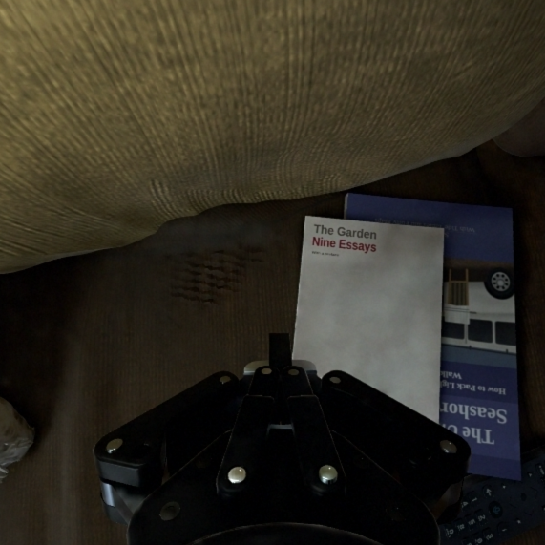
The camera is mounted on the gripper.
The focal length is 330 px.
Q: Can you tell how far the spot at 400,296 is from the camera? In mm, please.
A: about 286mm
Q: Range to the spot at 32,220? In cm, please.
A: about 20.5cm
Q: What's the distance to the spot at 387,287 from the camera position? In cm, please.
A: about 28.8cm
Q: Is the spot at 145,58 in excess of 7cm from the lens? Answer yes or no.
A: yes
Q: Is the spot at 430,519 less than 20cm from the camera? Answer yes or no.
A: yes
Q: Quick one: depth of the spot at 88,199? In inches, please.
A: about 8.1in
